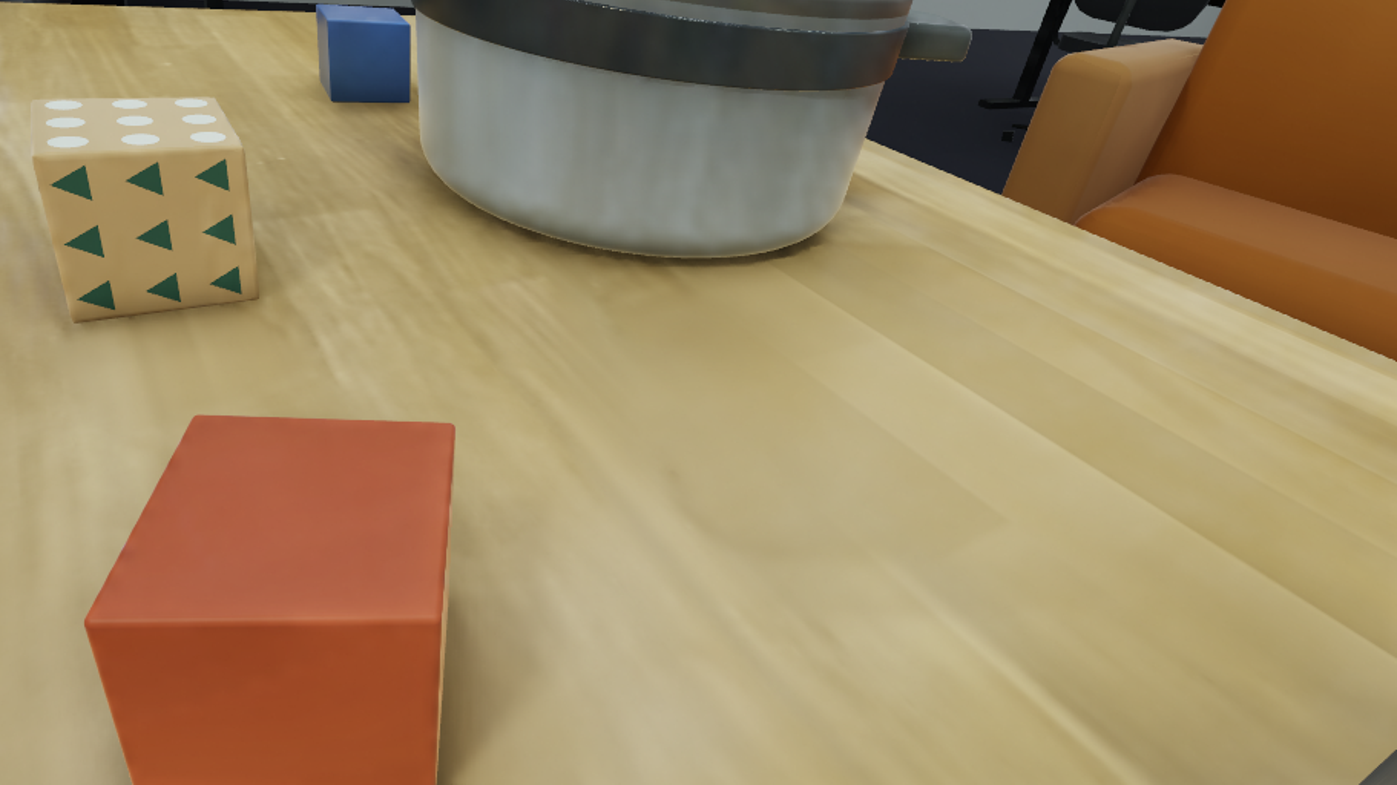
- open gripper how much for the blue cube located at (376, 57)? Give it in centimeters. Leave out the unit.
= 3
- which is deeper the small puzzle cube located at (118, 197) or the blue cube located at (376, 57)
= blue cube
